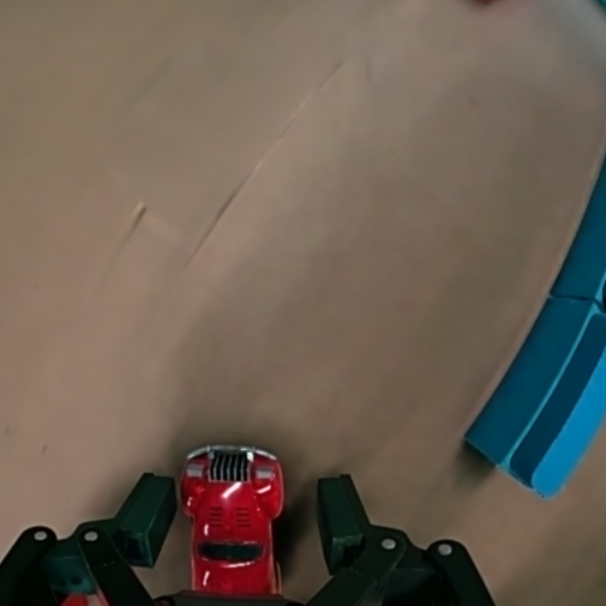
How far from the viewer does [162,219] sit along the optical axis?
0.513ft

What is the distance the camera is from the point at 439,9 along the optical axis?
0.543 feet

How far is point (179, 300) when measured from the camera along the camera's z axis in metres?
0.159

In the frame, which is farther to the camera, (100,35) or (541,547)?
(541,547)

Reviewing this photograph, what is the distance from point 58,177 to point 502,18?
299 millimetres

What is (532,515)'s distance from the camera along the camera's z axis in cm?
18.8

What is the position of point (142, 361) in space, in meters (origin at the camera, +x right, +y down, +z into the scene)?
(-0.077, 0.027, 0.158)

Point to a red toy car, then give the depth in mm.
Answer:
(228, 546), 133 mm

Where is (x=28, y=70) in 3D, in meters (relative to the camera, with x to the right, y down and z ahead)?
(-0.161, -0.151, 0.142)

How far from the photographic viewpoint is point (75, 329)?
0.504ft

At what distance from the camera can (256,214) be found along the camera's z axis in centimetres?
16.1

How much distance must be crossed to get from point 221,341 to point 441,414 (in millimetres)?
120

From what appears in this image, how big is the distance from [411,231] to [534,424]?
11.0cm

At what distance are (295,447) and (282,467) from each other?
1.3 cm

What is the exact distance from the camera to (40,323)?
0.496 ft

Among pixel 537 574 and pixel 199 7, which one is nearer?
pixel 199 7

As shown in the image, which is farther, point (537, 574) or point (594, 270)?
point (537, 574)

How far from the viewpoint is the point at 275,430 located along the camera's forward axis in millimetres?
166
